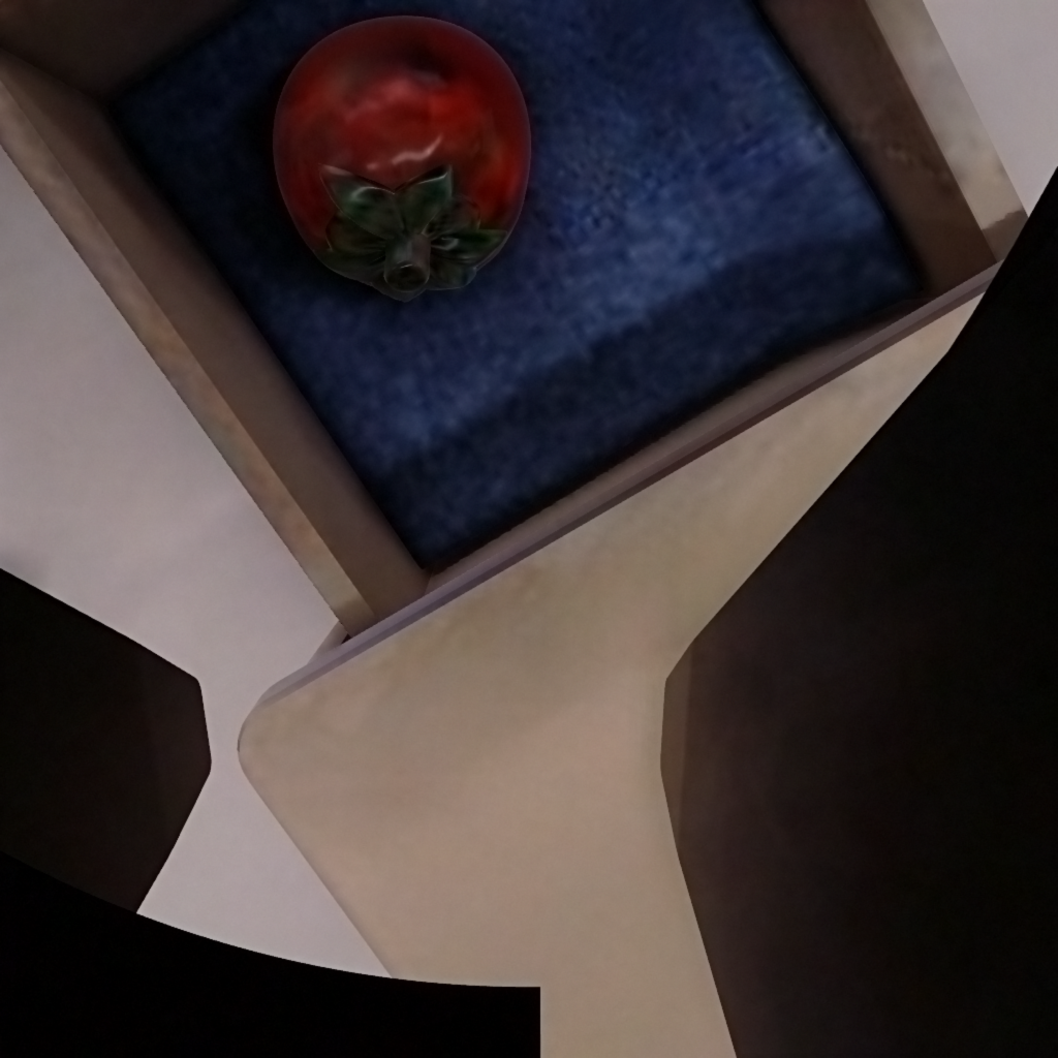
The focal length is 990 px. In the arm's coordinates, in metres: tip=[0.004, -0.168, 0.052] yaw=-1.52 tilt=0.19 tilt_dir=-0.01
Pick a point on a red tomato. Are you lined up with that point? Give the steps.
Red tomato: at (396, 133)
Spot straight below the gripper: (447, 654)
Gap right in the image ~ -0.008 m
Gap up in the image ~ 0.068 m
Image right, in the arm's axes = (cos(yaw), sin(yaw)) = (cos(-1.52), sin(-1.52)) = (0.051, -0.999)
Image up, in the arm's axes = (-sin(yaw), cos(yaw)) = (0.999, 0.051)
Move = gap right * image right + gap up * image up = -0.008 * (0.051, -0.999) + 0.068 * (0.999, 0.051) = (0.068, 0.011) m
Goal = tip + move = (0.004, -0.168) + (0.068, 0.011) = (0.072, -0.157) m
Length of the move = sqrt(0.068**2 + 0.011**2) = 0.069 m
Lined up (within 0.02 m)? 0.069 >= 0.02, so no
